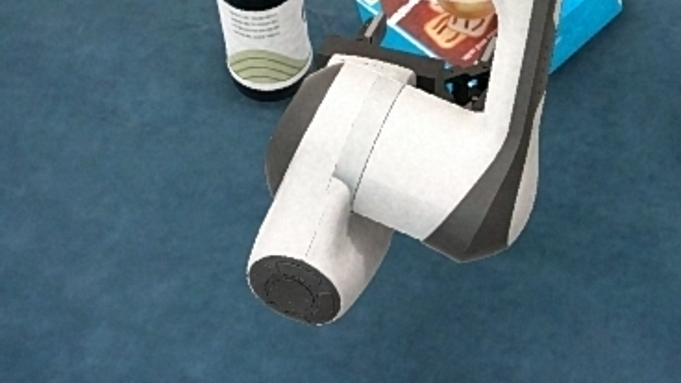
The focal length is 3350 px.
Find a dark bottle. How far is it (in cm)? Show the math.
Position in the image: (258, 0)
Endpoints: (222, 26), (305, 14)
Apparent size = sqrt((305 - 222)**2 + (26 - 14)**2) = 84 px
Real size ~ 6.5 cm
Depth = focal length * real size / apparent size = 3350 * 6.5 / 84 = 259.2 cm
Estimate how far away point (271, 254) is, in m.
2.315
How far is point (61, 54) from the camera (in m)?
2.728
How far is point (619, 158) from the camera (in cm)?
265.4
